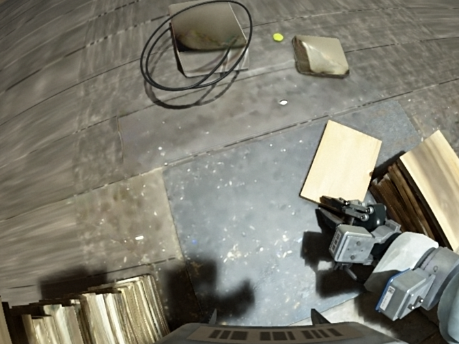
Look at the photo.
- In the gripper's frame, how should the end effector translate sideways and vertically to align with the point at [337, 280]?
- 131 mm right; 111 mm down
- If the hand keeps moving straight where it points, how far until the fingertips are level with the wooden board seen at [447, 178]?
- 187 mm
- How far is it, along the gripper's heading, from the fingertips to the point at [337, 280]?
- 253 mm
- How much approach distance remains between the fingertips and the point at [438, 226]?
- 164 mm
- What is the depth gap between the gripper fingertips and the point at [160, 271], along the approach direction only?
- 276 mm
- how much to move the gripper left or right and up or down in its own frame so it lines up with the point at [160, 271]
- 192 mm left; 112 mm down
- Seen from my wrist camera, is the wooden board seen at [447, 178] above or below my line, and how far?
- 70 mm up
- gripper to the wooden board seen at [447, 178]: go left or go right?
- right
